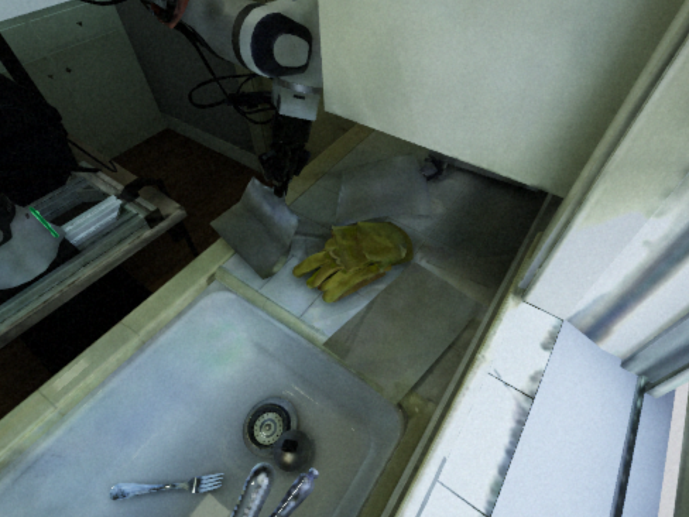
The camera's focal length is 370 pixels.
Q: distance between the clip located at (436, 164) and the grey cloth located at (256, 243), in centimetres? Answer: about 49.5 centimetres
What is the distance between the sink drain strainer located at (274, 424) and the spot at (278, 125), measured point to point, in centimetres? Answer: about 60.0 centimetres
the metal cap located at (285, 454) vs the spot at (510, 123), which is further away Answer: the metal cap located at (285, 454)
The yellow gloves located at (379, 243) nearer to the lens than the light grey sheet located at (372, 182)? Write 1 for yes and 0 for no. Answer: 1
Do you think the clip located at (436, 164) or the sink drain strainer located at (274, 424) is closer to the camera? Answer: the sink drain strainer
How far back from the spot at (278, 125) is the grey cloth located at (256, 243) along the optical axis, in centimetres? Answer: about 12.1 centimetres
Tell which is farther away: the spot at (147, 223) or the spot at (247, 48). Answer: the spot at (147, 223)
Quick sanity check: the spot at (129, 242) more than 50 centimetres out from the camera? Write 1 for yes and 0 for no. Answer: 1
